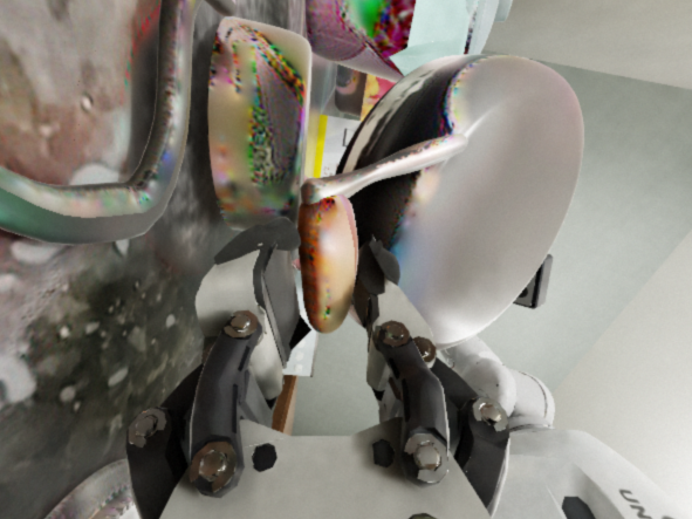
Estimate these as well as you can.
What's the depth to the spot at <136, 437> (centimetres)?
6.7 cm
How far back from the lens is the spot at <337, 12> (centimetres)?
31.1 cm
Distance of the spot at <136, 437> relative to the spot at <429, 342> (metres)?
0.083 m
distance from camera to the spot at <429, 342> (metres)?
0.091 m
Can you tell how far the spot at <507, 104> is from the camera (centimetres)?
12.9 cm
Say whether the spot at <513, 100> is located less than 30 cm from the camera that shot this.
Yes
